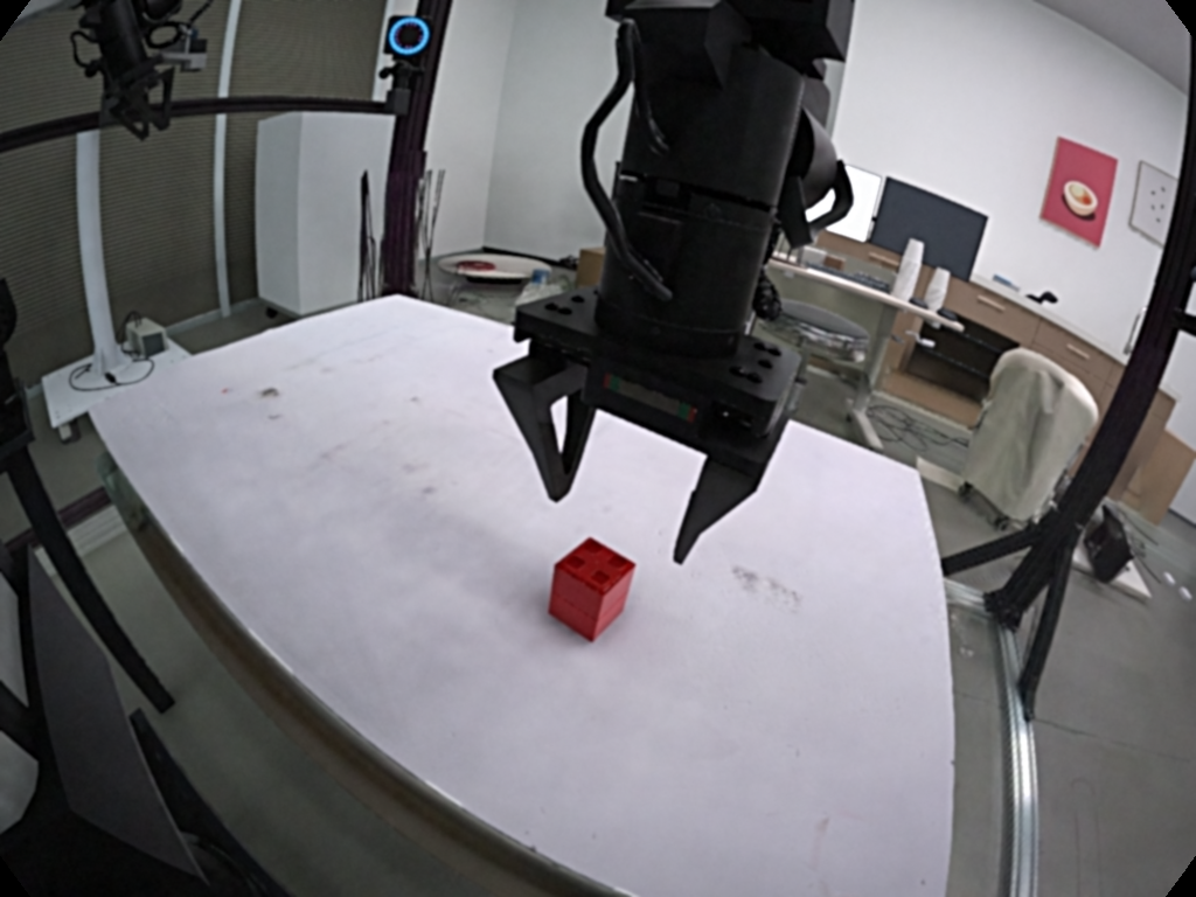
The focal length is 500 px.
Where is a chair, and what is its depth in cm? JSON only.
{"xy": [1014, 457], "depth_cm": 144.0}
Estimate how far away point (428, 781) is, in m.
0.170
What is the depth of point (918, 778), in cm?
18.6
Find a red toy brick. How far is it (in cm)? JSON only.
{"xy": [558, 610], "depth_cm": 25.7}
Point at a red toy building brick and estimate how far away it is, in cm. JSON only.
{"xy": [597, 589], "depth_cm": 23.4}
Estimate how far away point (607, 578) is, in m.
0.242
